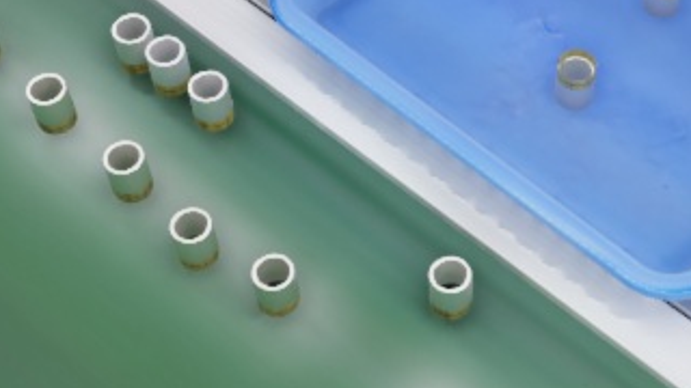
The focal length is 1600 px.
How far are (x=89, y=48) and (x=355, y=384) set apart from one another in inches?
11.23

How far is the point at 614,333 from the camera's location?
2.811 feet

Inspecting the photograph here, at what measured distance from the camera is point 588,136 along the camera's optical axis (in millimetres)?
929

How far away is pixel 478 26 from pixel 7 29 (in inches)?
11.43

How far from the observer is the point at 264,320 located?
0.884 m

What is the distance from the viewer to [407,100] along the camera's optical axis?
0.911 metres

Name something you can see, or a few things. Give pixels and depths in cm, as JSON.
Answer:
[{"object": "sleeve", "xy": [573, 89], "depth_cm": 92.3}]

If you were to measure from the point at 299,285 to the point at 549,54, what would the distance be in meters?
0.214

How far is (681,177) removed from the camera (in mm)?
909

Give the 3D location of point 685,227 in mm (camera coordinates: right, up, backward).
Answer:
(192, -19, -890)

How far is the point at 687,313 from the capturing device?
862 millimetres

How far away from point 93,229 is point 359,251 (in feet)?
0.497

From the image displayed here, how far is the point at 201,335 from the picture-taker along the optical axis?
88.3 centimetres

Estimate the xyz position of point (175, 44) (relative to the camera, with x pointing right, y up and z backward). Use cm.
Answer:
(-10.0, 8.9, -95.7)

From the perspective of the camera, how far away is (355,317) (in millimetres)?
881
